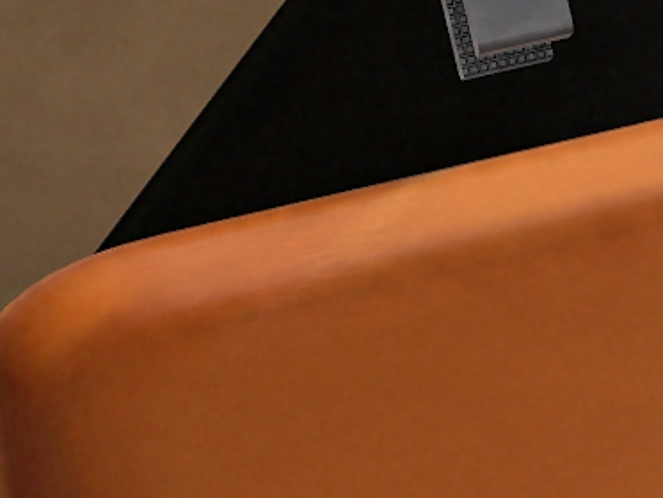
Measured from the camera, the point at (619, 251) is 577 mm away.
The point at (182, 155) lies at a distance from the point at (212, 128) of about 11 mm.
For the point at (182, 155) versus the point at (525, 376), closer to the camera is the point at (525, 376).
For the point at (279, 88) versus the point at (260, 367), the deeper object is the point at (279, 88).
The direct distance between the point at (619, 251) and the point at (279, 88) works out to 107 mm.
The z-distance from the camera to the point at (212, 128) is 645 mm.
